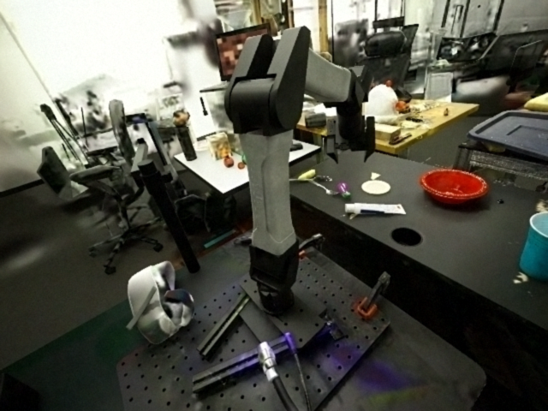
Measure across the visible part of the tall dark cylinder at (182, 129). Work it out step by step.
Real size ~ 32.9 cm
Opposite edges: (179, 108), (188, 160)
Apparent size = sqrt((188 - 179)**2 + (160 - 108)**2) = 53 px
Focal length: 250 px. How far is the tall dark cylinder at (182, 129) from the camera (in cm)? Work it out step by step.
Distance from the camera = focal length * real size / apparent size = 250 * 32.9 / 53 = 155.2 cm
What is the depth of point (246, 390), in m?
0.417
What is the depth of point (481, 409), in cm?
91.4
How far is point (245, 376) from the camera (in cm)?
43.4
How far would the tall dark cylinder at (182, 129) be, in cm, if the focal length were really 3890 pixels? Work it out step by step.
Distance from the camera = focal length * real size / apparent size = 3890 * 32.9 / 53 = 2414.7 cm
